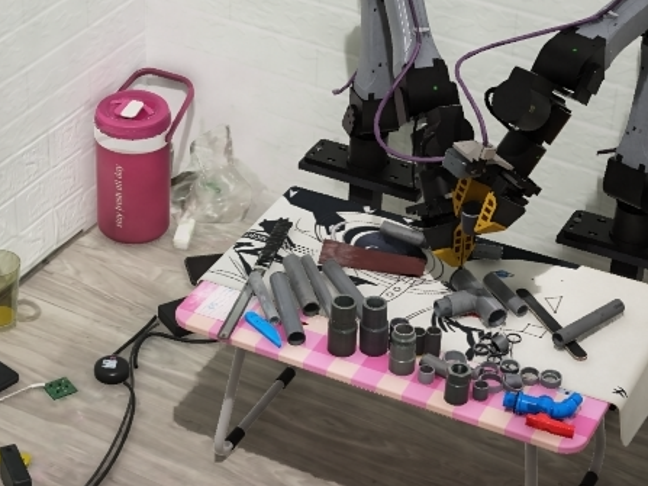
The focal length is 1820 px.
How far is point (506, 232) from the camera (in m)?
3.041
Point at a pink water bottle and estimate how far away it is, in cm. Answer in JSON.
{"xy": [126, 208], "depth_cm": 321.9}
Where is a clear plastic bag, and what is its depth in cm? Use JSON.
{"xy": [209, 199], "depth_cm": 330.8}
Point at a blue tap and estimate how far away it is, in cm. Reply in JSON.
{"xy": [540, 419], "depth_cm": 236.5}
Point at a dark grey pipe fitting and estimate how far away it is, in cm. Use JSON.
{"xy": [374, 321], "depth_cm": 248.1}
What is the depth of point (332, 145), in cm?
297.4
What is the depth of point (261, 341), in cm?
254.2
